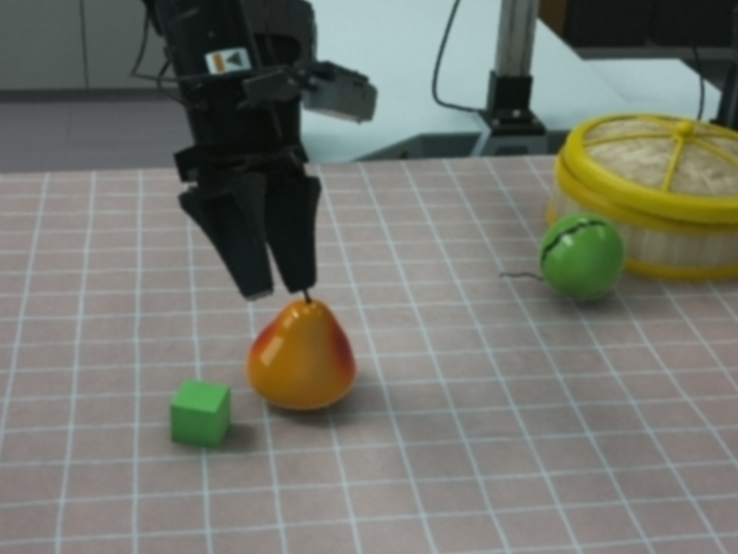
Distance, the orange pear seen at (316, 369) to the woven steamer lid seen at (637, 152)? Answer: Approx. 42.9cm
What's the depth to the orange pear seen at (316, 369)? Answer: Approx. 84.3cm
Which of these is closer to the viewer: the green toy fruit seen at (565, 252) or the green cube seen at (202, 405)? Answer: The green cube
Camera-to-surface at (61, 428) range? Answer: Approx. 83.9cm
